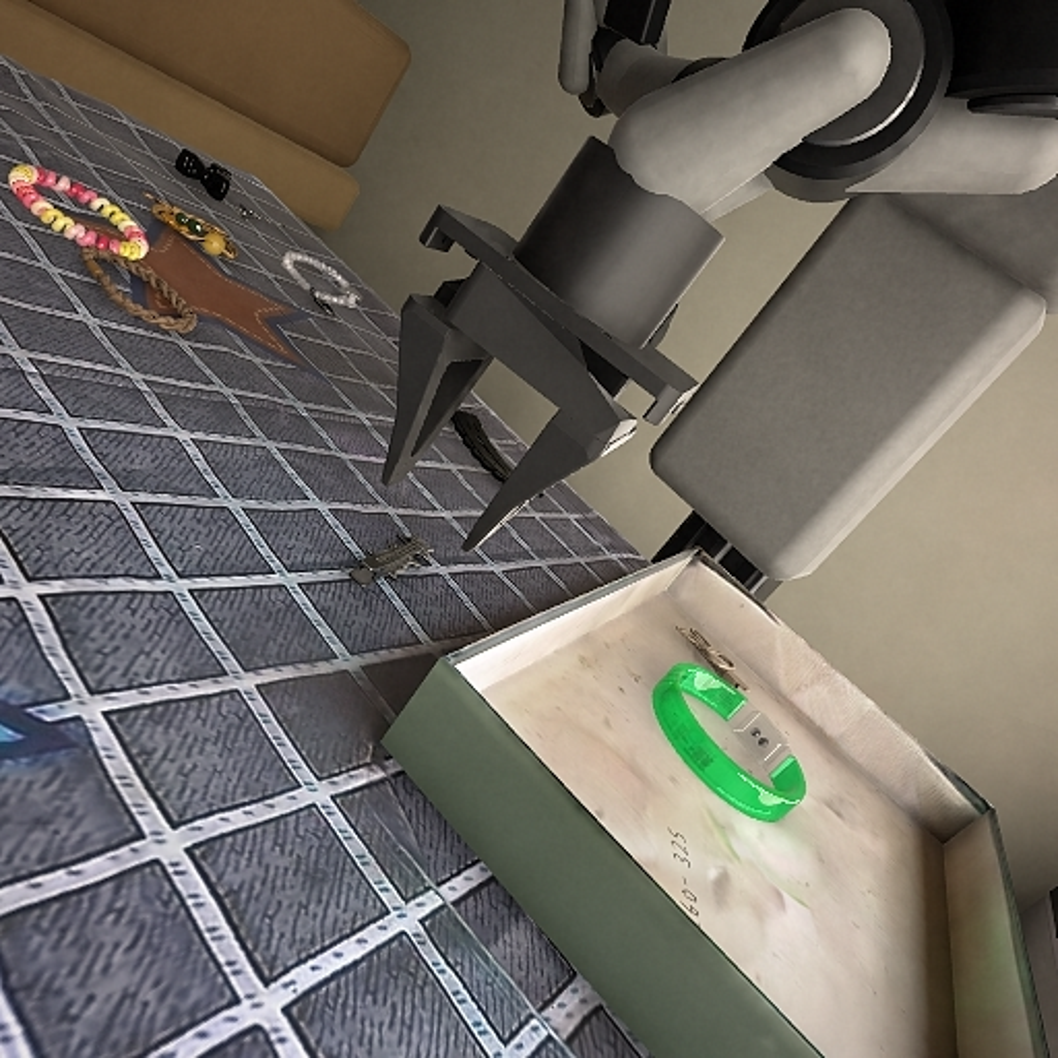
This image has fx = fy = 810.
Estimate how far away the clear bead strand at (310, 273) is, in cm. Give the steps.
Physical size: about 6.1 cm
Opposite edges: (286, 252), (347, 307)
Size in pixels = sqrt((347 - 286)^2 + (307 - 252)^2) = 82 px
Distance from the camera = focal length * physical size / size in pixels = 810 * 6.1 / 82 = 60.3 cm
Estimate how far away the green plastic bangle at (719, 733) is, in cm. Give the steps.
Physical size: about 7.5 cm
Opposite edges: (663, 677), (793, 807)
Size in pixels = sqrt((793 - 663)^2 + (807 - 677)^2) = 184 px
Distance from the camera = focal length * physical size / size in pixels = 810 * 7.5 / 184 = 33.0 cm
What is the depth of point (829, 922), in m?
0.31
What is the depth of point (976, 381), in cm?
59.4
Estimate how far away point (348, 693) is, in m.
0.26
